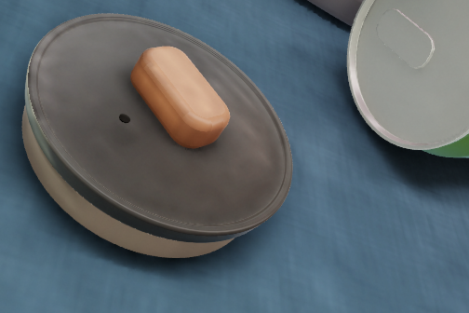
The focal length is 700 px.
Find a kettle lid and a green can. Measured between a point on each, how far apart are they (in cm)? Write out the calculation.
Kettle lid: pixel (112, 108), depth ≈ 13.2 cm
Green can: pixel (464, 88), depth ≈ 17.4 cm
Offset across the image ≈ 8.2 cm
Depth offset = 17.4 - 13.2 = 4.2 cm
Total distance = √(offset across the image² + depth offset²) = √(8.2² + 4.2²) = 9.2 cm
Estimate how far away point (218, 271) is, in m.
0.136
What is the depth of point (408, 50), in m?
0.188
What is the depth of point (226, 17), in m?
0.206
